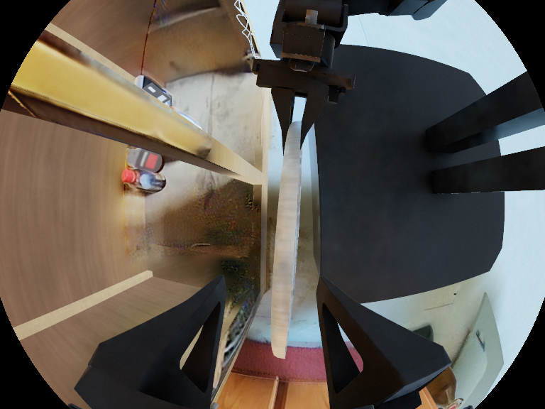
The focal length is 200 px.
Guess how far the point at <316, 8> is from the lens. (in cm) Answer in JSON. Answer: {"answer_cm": 13}
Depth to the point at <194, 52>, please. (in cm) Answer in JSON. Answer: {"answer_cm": 40}
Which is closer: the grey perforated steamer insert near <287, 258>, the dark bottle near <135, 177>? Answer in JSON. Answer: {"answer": "grey perforated steamer insert"}
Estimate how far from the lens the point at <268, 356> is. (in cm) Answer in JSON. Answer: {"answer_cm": 54}
